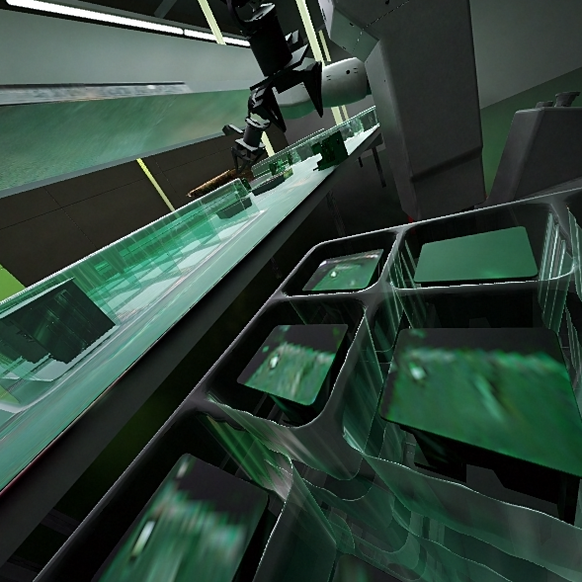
Q: Depth reading at the green boxy component at <328, 147>?
A: about 21 in
Q: Give me the direct distance from the green boxy component at <328, 147> to the spot at pixel <506, 200>.
A: about 19 in
Q: Work out how far the clear plastic tray at <85, 322> is from the camera's viewpoint.
A: about 8 in
Q: Can you tell how far the spot at pixel <472, 343> is from the camera?
A: about 4 in
Q: Given the spot at pixel <506, 200> and the spot at pixel <135, 327>, return the one closer to the camera.
A: the spot at pixel <135, 327>
Q: Please tell me whether the spot at pixel <461, 422> or the spot at pixel <124, 342> is farther from the camera.
A: the spot at pixel <124, 342>
Q: Which has the lower depth value, the spot at pixel <464, 56> or the spot at pixel <564, 104>?
A: the spot at pixel <464, 56>
Q: Quick check: how far is the spot at pixel <564, 104> from the clear plastic tray at <85, 322>?
A: about 37 in
